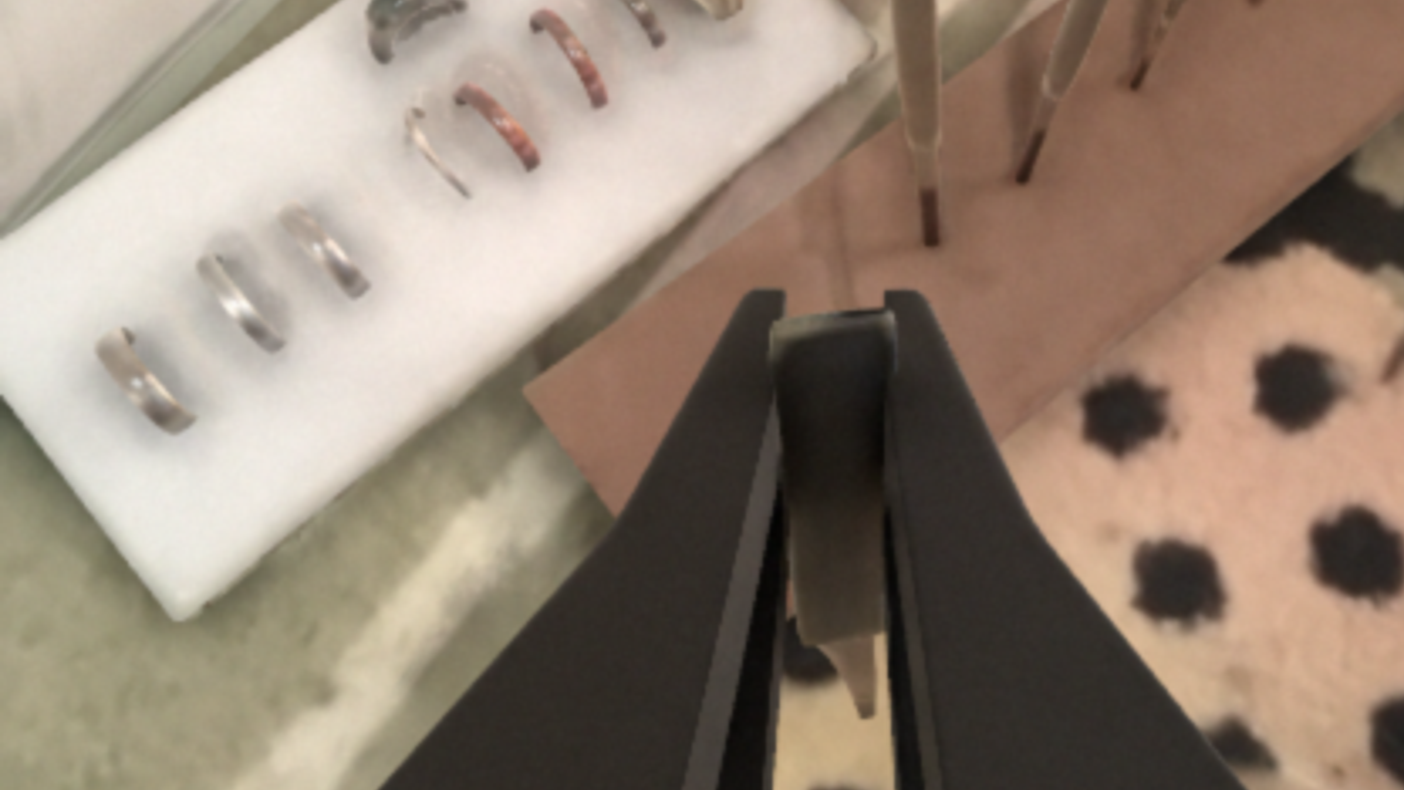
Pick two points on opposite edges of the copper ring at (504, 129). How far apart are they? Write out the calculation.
Actual size ≈ 2.0 cm
Edge pixels: (459, 85), (539, 161)
Size in the image = √((539 - 459)² + (161 - 85)²) = 110 px
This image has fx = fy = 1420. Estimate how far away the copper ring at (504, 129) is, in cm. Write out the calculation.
Distance from the camera = focal length × actual size / size in the image = 1420 × 2.0 / 110 = 25.8 cm
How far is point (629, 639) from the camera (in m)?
0.074
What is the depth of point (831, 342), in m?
0.094
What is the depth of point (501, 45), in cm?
27.4
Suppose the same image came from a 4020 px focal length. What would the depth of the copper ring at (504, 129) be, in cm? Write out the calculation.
Distance from the camera = focal length × actual size / size in the image = 4020 × 2.0 / 110 = 73.1 cm
